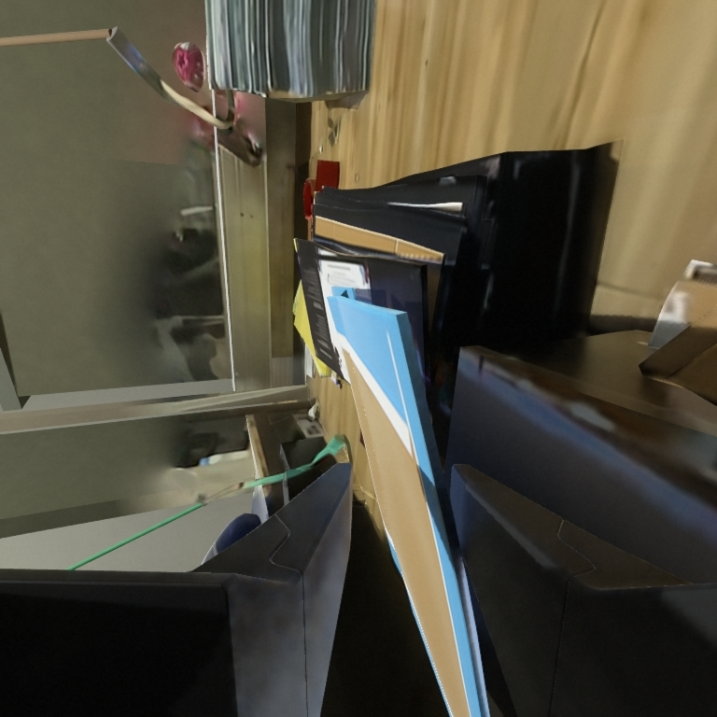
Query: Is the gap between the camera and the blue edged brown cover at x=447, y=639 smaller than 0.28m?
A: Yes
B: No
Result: A
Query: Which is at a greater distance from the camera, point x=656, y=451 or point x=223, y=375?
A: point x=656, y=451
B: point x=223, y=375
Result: B
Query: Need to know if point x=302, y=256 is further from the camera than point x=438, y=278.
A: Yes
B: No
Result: A
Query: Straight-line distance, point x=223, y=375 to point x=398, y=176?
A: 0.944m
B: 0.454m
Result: A
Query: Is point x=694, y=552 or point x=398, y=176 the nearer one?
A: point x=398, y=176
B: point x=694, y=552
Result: B
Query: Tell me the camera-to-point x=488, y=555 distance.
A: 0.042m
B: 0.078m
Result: B
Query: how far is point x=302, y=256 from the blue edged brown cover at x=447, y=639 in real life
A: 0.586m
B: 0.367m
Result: A
